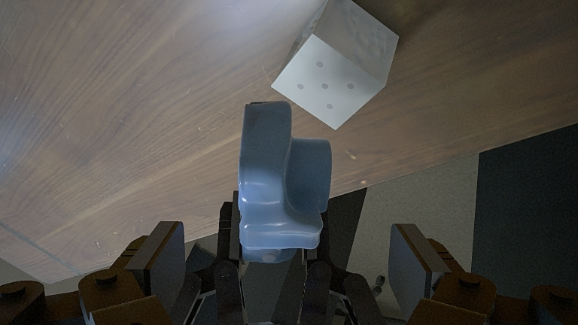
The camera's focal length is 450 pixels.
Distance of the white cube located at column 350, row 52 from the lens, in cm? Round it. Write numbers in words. Twenty-seven centimetres.
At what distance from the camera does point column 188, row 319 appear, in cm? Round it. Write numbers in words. Twenty-four centimetres.
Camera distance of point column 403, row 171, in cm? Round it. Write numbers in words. Thirty-nine centimetres.
